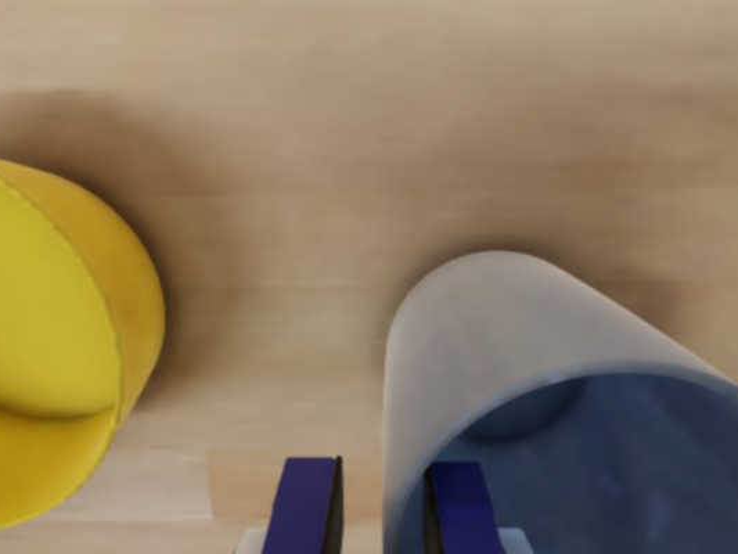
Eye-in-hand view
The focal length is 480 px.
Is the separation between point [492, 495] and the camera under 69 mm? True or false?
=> false
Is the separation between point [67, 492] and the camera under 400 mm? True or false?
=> true
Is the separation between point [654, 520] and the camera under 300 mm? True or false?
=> true
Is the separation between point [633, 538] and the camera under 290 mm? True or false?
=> true
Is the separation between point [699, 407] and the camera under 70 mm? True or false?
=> false
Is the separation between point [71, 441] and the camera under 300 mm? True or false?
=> true
